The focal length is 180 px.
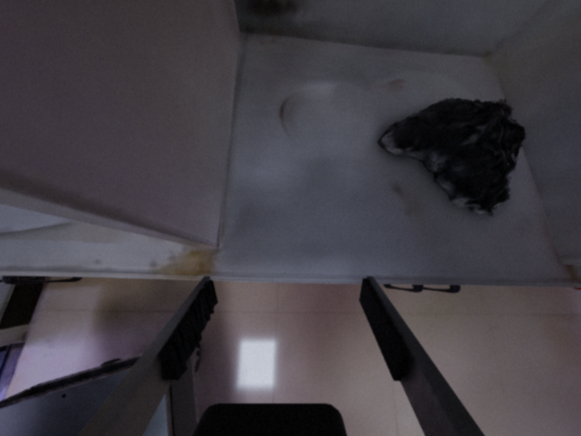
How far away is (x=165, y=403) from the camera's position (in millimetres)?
511

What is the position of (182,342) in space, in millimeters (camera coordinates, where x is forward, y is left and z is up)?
(87, 50, -59)

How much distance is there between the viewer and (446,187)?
0.184 metres

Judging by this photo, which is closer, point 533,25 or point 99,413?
point 99,413

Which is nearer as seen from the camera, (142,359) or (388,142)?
(142,359)

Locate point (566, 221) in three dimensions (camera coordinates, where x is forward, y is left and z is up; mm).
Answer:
(170, -269, -3)

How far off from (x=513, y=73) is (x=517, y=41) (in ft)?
0.119

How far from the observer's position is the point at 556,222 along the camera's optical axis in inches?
6.94

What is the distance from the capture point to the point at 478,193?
165 mm

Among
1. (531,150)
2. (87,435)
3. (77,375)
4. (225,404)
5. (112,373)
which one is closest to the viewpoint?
(225,404)

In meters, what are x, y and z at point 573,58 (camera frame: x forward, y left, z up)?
(0.172, -0.275, 0.154)

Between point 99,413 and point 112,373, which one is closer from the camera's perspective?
point 99,413

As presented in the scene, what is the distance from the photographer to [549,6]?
0.191 meters

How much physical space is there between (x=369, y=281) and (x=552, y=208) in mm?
234

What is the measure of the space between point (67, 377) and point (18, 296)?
57.8cm

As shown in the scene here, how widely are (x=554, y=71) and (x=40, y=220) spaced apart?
0.510 metres

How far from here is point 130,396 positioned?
0.062 metres

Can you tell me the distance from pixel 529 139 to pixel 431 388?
0.302 metres

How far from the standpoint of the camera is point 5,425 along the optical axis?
19.29 inches

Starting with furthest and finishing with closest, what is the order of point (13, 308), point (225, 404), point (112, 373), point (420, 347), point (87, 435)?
point (13, 308), point (112, 373), point (420, 347), point (87, 435), point (225, 404)

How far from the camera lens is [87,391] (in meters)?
0.515

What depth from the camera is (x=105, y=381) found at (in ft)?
1.712

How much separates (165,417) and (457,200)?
0.822 metres
